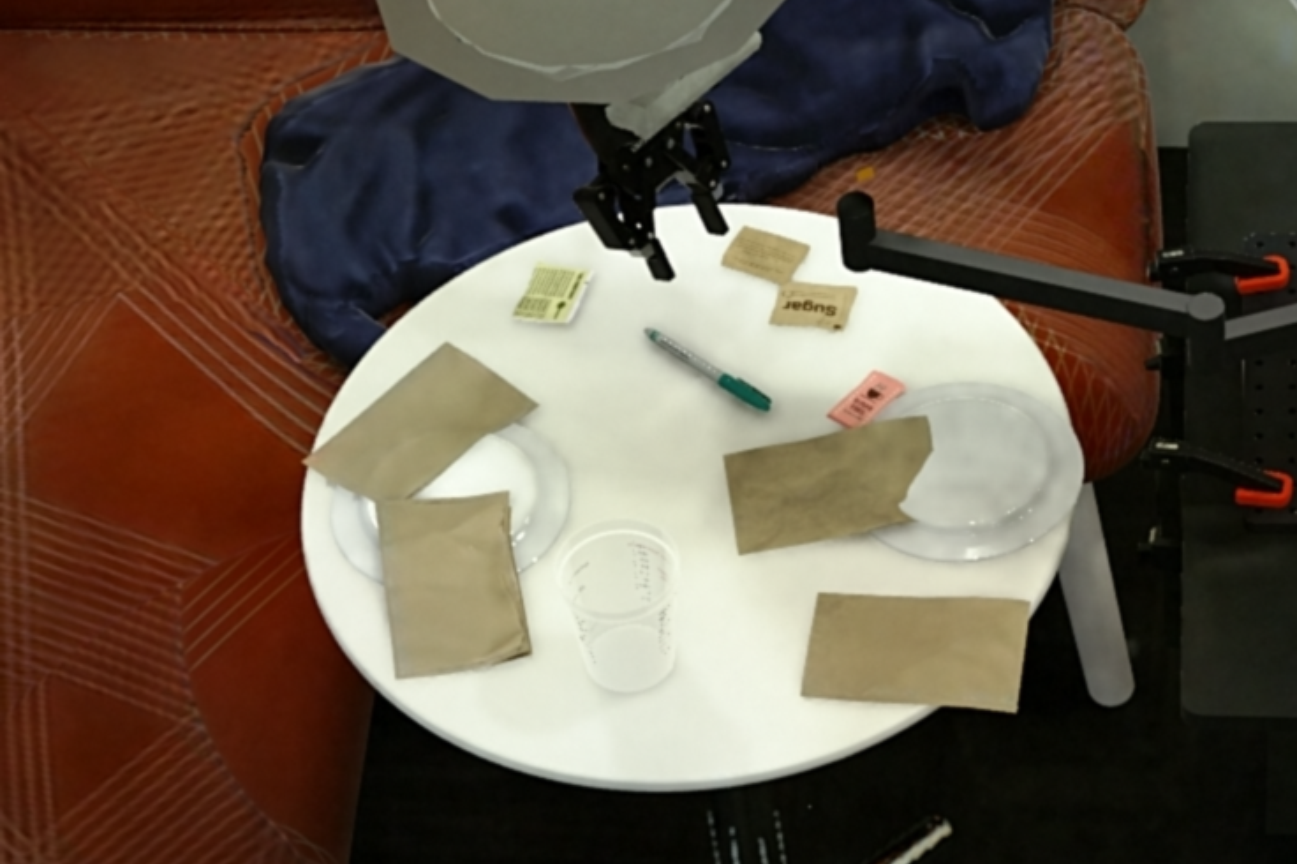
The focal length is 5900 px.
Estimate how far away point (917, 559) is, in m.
4.53
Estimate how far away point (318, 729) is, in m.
4.82
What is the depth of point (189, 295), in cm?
517.4
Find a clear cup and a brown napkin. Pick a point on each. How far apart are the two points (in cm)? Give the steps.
Clear cup: at (637, 642), depth ≈ 440.6 cm
Brown napkin: at (899, 651), depth ≈ 446.6 cm
Gap across the image ≈ 19.6 cm
Depth gap = 446.6 − 440.6 = 6.0 cm
Total distance = √(gap across the image² + depth gap²) = √(19.6² + 6.0²) = 20.5 cm
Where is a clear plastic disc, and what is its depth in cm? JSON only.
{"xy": [978, 454], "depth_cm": 458.6}
